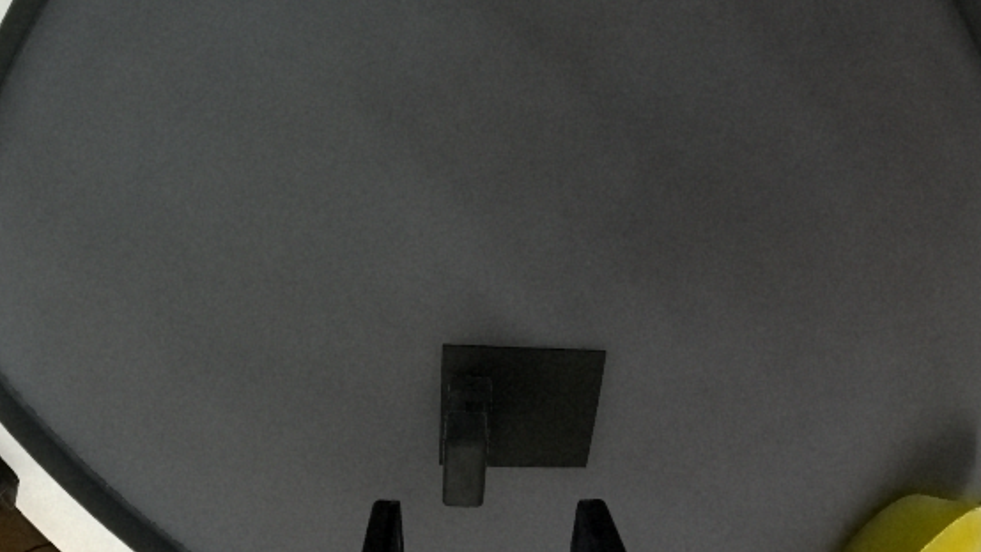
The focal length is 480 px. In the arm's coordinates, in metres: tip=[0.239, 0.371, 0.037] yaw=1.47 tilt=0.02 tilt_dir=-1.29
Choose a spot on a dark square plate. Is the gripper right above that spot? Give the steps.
Dark square plate: pixel (502, 384)
Going straight down, the gripper lands at: (482, 390)
Offset right in the picture ≈ 0.008 m
Offset up in the picture ≈ -0.004 m
Picture right, in the arm's axes = (cos(yaw), sin(yaw)) = (cos(1.47), sin(1.47)) = (0.101, 0.995)
Picture up, in the arm's axes = (-sin(yaw), cos(yaw)) = (-0.995, 0.101)
Move = offset right × picture right + offset up × picture up = 0.008 × (0.101, 0.995) + (-0.004) × (-0.995, 0.101) = (0.005, 0.008) m
Goal = tip + move = (0.239, 0.371) + (0.005, 0.008) = (0.244, 0.379) m
Distance to move = √(0.005² + 0.008²) = 0.009 m
Lined up (within 0.02 m)? 0.009 < 0.02, so yes
